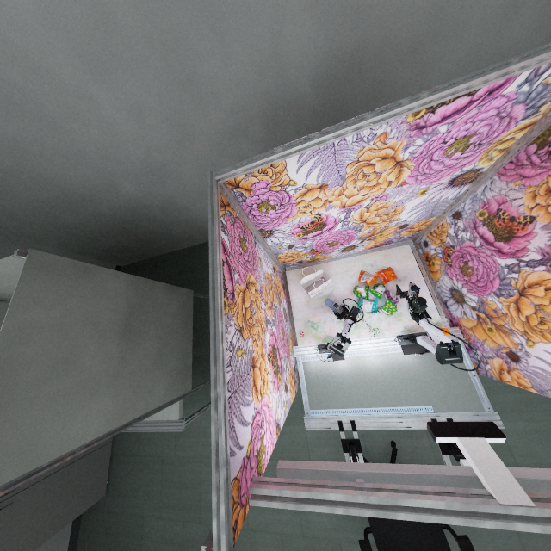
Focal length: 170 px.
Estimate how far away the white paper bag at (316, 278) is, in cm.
153.0
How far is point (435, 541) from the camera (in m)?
1.174
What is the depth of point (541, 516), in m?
0.349
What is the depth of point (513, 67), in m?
0.444
